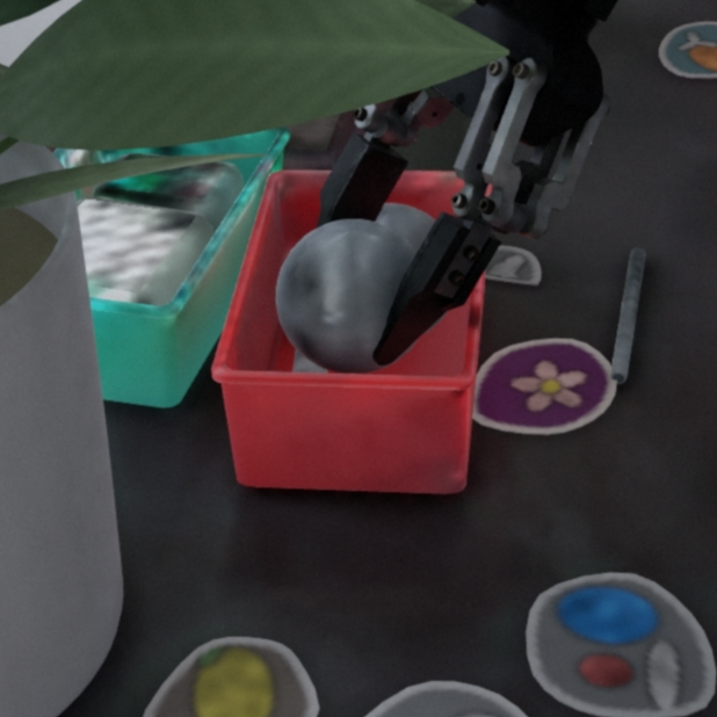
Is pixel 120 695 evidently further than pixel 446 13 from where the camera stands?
Yes

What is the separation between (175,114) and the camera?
39.2cm

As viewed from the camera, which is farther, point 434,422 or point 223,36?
point 434,422

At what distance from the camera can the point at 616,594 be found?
614 mm

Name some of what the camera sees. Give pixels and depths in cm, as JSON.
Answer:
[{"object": "round sticker", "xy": [231, 680], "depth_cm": 59.0}]

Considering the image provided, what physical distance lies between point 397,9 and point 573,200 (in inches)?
17.66

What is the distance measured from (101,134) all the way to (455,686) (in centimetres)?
25.5

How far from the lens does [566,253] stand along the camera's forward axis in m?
0.789

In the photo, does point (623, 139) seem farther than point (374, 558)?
Yes

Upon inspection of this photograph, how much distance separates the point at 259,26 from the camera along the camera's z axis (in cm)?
39.5

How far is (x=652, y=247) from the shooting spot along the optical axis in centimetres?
79.0

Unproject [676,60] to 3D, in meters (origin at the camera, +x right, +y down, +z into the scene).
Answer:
(0.162, -0.151, 0.926)

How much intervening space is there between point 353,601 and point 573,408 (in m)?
0.131

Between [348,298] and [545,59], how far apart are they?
0.107 metres

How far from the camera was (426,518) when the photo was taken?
65.3 centimetres

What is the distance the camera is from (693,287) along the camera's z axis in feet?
2.505

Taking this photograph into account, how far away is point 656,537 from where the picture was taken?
2.094 feet

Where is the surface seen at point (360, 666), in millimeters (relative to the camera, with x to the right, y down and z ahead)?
(1, 101, 594)
